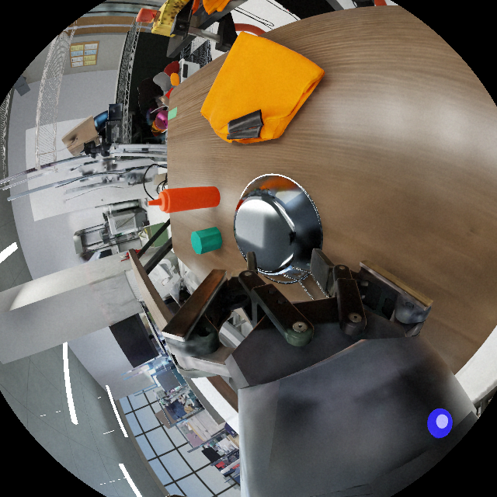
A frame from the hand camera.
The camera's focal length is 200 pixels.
The red squeeze bottle seen at (184,203), relative to the gripper: left side or right side?
Left
In the image from the wrist camera, what shift lines the gripper up on the orange cloth seen at (278,83)?
0.001 metres to the right, 0.173 metres up
How far left/right must the TCP travel to sit in line with the green block seen at (199,241)?
0.105 metres to the left
The surface at (313,72), left of the hand or right of it?
Right
How far forward is the orange cloth seen at (278,83), measured from the fingertips along where the gripper points?
Around 0.042 metres
What planar nudge makes the fingers point straight at the surface at (283,183)?
0.007 metres to the right, 0.063 metres up
